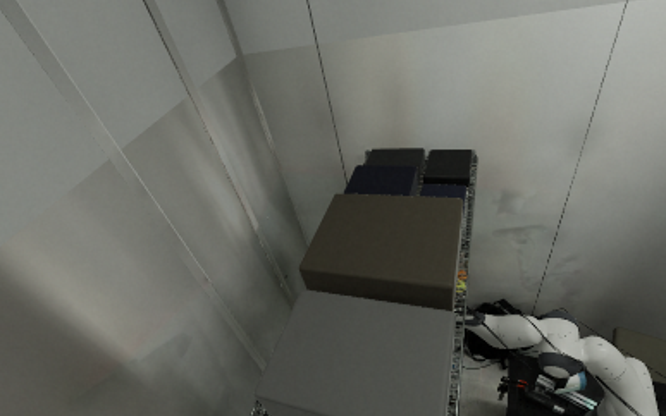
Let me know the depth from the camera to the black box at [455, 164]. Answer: From the lens, the black box at [455, 164] is about 1.54 m away.
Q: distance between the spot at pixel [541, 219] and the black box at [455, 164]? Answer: The 3D distance between the spot at pixel [541, 219] and the black box at [455, 164] comes to 0.69 m.
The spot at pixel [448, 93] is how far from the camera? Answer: The spot at pixel [448, 93] appears at a camera distance of 1.58 m.
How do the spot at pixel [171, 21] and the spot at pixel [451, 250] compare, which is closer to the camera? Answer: Depth-wise, of the spot at pixel [171, 21] and the spot at pixel [451, 250], the nearer is the spot at pixel [451, 250].
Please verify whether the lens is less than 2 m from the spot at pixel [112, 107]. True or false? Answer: True
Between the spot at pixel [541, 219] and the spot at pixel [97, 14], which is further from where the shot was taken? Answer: Comparing the spot at pixel [541, 219] and the spot at pixel [97, 14], the more distant object is the spot at pixel [541, 219].
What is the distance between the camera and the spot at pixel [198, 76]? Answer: The spot at pixel [198, 76] has a depth from the camera of 1.47 m.
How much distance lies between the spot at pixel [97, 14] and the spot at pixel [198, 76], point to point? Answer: The distance separating the spot at pixel [97, 14] and the spot at pixel [198, 76] is roughly 0.43 m.
